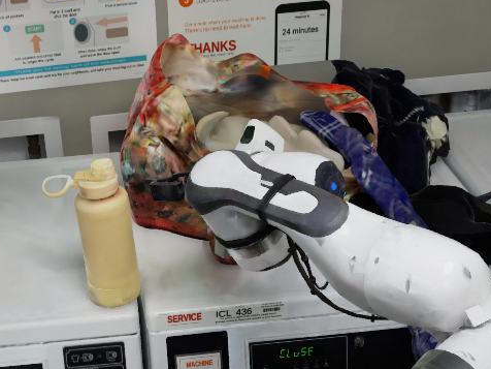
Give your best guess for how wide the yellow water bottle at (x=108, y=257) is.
About 0.09 m
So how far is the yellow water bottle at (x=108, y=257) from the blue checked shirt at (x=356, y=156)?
About 0.49 m
